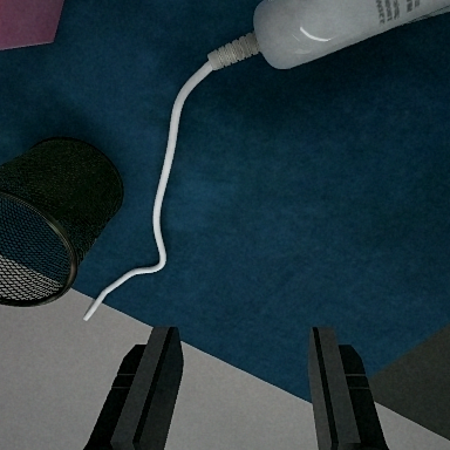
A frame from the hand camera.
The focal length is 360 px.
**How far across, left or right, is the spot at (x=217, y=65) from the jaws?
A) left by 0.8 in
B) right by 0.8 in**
A) left by 0.8 in

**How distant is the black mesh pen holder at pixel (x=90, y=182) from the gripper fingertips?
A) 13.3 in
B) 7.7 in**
B) 7.7 in

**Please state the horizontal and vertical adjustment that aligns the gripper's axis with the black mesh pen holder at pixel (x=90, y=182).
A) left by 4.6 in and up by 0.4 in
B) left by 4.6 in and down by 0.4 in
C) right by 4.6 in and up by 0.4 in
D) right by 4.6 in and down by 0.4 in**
B) left by 4.6 in and down by 0.4 in

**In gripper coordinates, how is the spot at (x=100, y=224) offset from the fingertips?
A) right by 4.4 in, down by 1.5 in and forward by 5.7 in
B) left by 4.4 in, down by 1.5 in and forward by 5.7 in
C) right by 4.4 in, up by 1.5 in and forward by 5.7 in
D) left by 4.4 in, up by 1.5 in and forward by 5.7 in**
B) left by 4.4 in, down by 1.5 in and forward by 5.7 in

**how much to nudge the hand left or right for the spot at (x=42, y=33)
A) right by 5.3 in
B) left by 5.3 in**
B) left by 5.3 in

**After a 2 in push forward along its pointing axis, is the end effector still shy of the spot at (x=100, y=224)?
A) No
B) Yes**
B) Yes

